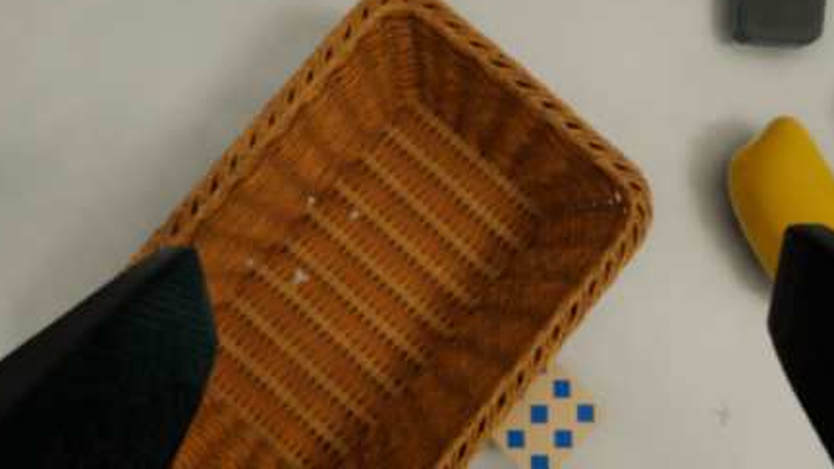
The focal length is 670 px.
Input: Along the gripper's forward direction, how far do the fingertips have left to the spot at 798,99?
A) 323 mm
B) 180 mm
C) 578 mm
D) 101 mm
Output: A
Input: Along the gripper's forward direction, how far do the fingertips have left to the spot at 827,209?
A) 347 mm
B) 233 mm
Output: B
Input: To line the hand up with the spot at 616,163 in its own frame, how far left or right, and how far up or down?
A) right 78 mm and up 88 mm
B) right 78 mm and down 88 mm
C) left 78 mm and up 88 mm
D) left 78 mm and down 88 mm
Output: B
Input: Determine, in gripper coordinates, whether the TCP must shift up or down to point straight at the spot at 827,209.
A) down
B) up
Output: A
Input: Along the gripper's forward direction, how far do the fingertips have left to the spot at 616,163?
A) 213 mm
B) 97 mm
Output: A
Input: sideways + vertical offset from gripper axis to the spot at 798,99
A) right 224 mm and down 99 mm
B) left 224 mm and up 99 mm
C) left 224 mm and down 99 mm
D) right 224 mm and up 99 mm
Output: A
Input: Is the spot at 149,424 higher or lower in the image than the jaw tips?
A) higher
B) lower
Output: B
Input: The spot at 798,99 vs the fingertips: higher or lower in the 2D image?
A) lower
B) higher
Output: B
